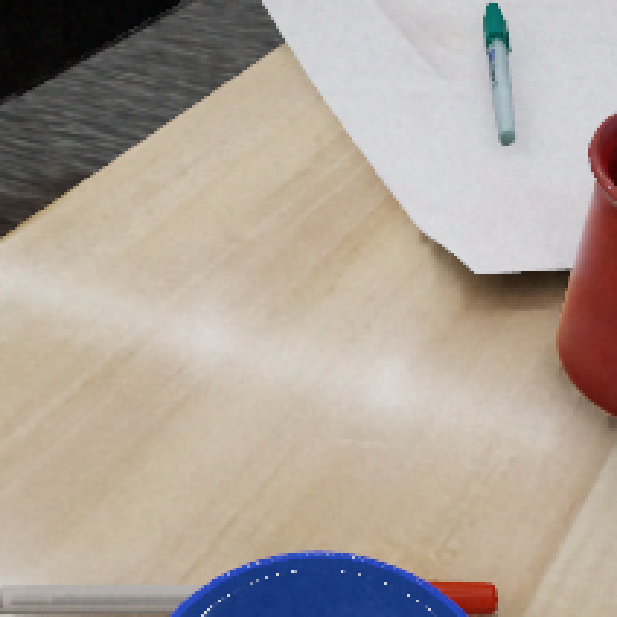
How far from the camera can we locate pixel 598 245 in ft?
1.012

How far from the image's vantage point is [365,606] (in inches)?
6.36

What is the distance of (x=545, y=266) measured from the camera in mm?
377

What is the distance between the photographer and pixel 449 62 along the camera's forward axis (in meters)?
0.532

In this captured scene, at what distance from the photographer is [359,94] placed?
504 mm

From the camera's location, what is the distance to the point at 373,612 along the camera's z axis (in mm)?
161

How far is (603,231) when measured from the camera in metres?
0.304

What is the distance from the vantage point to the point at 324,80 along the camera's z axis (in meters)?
0.515
